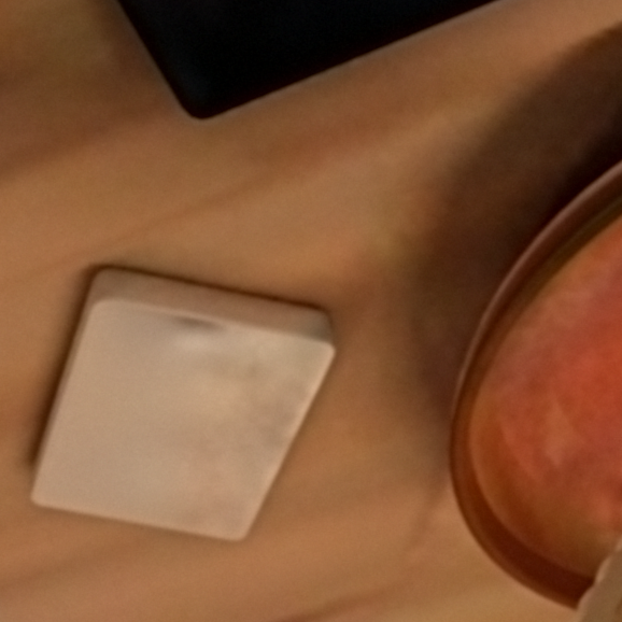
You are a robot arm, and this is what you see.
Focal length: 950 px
(1) Does the white rectangular block @ (192, 400) or the spot at pixel (136, 541) sit farther from the camera?
Solution: the spot at pixel (136, 541)
(2) Identify whichever of the spot at pixel (116, 483) and the spot at pixel (251, 144) lies farther from the camera.
Solution: the spot at pixel (116, 483)
(3) Compute the depth of the spot at pixel (187, 256) in camera coordinates. No need to be exact.
Solution: 11 inches
(4) Which sits in front relative to the camera, the spot at pixel (492, 138) or the spot at pixel (560, 585)?
Solution: the spot at pixel (492, 138)
(5) What's the spatial distance between the white rectangular block @ (192, 400) and the spot at pixel (550, 367)? No need to be exact.
Solution: 5 inches
(6) How far is the spot at pixel (550, 367) from me, looking through this camera? No need to be exact.
Solution: 12 inches
(7) If you stretched a string from the spot at pixel (492, 138) straight to the spot at pixel (136, 541), how long would it be? No need to be exact.
Solution: 8 inches
